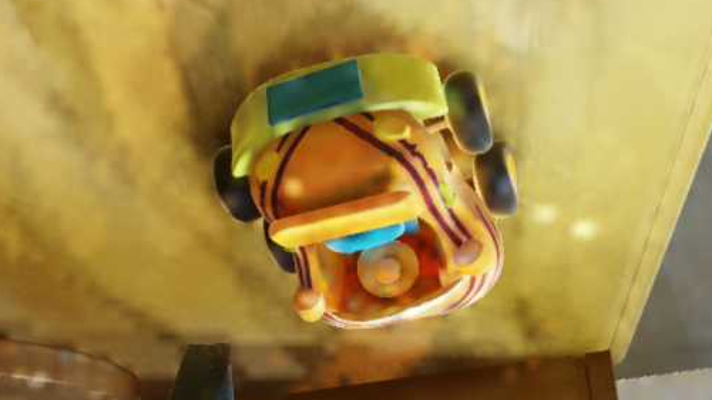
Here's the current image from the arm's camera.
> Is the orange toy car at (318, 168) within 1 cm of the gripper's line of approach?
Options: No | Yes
No
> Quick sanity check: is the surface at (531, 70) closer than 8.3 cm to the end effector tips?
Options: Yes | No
No
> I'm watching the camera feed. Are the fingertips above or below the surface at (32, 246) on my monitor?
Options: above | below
below
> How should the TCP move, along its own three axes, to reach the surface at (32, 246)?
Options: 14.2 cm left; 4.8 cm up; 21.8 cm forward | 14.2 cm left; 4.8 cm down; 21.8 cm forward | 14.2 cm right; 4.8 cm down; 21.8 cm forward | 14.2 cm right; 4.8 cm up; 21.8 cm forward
14.2 cm left; 4.8 cm down; 21.8 cm forward
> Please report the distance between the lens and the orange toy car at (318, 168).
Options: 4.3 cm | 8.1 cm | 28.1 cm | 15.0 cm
28.1 cm
